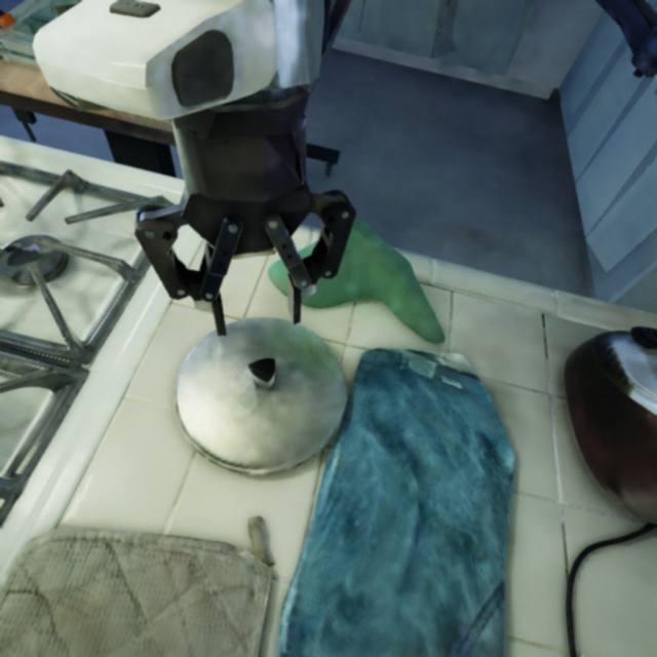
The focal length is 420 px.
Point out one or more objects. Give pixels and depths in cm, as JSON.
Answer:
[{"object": "silver lid", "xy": [268, 425], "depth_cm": 36.6}, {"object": "burner grate", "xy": [136, 276], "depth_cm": 46.2}]

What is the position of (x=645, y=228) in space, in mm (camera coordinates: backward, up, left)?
(-1467, 348, -1101)

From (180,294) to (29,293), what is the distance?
0.298 meters

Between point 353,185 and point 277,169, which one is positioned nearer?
point 277,169

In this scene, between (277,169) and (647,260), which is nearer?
(277,169)

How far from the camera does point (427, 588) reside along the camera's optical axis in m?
0.325

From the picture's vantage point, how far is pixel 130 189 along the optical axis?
537 millimetres

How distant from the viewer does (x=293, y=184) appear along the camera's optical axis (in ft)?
0.793

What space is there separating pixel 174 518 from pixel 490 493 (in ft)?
0.877

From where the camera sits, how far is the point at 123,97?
15.2 centimetres

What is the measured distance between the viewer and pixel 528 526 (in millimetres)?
373

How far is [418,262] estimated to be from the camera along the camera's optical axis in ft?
1.716

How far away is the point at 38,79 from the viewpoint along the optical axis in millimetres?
739

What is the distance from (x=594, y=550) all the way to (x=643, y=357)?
0.177 m

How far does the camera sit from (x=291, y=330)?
1.399 feet

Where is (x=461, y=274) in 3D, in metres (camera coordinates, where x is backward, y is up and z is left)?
(-0.521, 0.067, -0.164)

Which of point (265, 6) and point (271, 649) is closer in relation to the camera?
point (265, 6)
